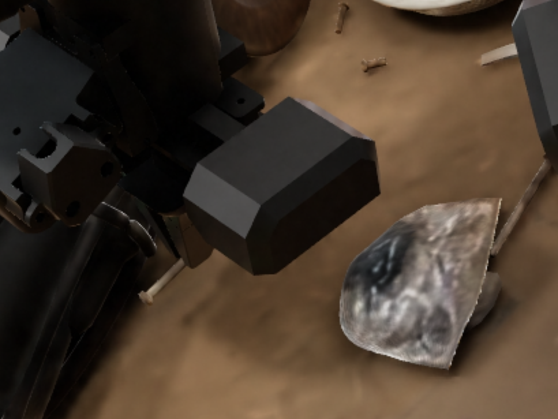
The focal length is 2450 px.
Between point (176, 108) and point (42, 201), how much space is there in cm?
6.8

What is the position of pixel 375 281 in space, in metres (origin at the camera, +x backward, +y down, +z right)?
(-0.926, 0.027, 0.037)

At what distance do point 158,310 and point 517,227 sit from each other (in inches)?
5.89

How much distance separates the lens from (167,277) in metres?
0.957

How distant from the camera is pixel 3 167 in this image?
0.843 metres

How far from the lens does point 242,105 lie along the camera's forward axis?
2.917 ft

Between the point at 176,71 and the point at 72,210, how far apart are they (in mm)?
64

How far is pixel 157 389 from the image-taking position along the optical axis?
95.2 cm

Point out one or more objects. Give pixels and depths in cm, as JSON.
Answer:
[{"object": "long thin metal fastener", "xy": [530, 197], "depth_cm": 93.8}, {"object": "long metal nail", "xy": [158, 287], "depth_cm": 95.6}]

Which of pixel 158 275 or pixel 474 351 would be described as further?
pixel 158 275

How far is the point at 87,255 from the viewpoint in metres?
0.964

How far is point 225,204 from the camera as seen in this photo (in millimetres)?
842

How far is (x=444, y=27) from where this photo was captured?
1023mm

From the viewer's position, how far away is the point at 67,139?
82.5 cm

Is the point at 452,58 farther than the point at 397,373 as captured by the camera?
Yes

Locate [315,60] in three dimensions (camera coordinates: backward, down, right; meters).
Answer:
(-1.040, -0.063, 0.016)

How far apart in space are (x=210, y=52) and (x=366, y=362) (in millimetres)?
135

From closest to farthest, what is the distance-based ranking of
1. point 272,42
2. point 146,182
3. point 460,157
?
point 146,182, point 460,157, point 272,42
